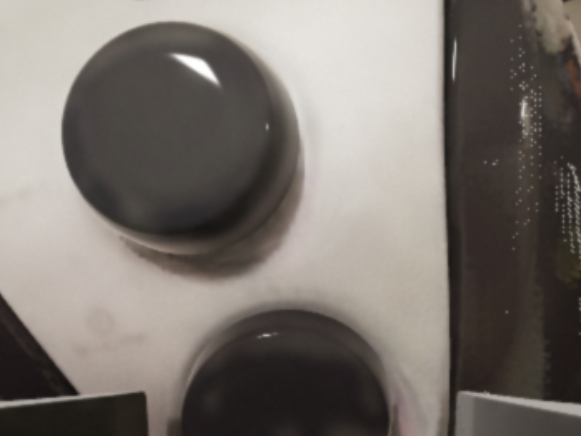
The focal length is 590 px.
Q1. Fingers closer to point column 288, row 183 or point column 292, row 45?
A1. point column 288, row 183

